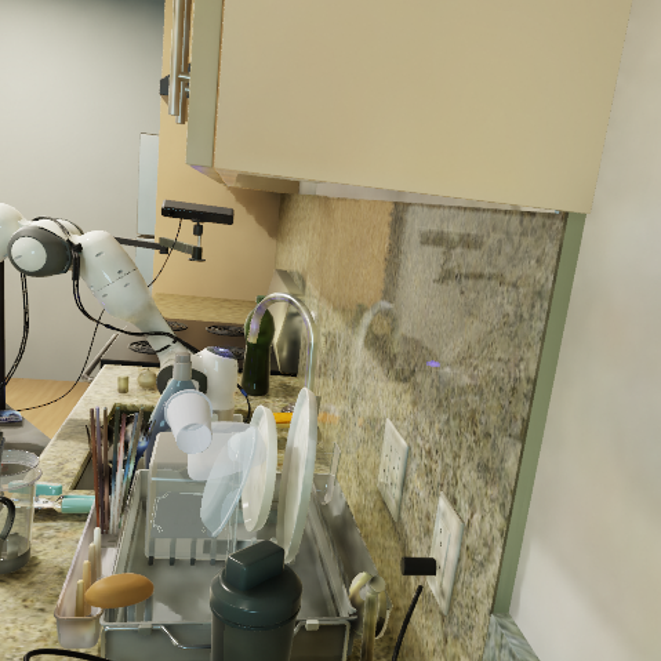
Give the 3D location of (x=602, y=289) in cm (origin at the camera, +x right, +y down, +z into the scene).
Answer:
(20.6, -3.1, 49.6)

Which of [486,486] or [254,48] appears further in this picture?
[486,486]

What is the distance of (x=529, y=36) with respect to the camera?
488mm

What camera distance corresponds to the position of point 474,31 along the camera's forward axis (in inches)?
18.96

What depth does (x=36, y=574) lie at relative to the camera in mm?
950

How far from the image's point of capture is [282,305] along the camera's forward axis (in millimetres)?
2267

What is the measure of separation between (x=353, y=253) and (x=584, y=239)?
0.87 metres

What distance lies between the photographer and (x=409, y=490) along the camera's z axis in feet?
2.86

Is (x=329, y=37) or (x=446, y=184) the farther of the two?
(x=446, y=184)

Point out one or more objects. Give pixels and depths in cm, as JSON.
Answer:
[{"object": "orange oval disc", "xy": [124, 584], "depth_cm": 75.5}, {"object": "large white plate", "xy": [287, 531], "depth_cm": 98.9}, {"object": "dark shaker bottle", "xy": [244, 631], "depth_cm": 60.9}]

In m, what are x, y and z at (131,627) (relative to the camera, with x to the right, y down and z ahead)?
(-0.221, 0.330, 0.723)

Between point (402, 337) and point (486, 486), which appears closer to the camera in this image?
point (486, 486)

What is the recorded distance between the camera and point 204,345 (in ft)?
7.92

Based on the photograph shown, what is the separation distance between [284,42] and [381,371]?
66.9cm

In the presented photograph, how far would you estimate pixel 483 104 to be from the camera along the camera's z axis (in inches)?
19.41

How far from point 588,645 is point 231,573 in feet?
1.06

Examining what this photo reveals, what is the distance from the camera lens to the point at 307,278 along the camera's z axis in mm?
2112

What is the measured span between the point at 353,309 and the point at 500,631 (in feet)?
2.71
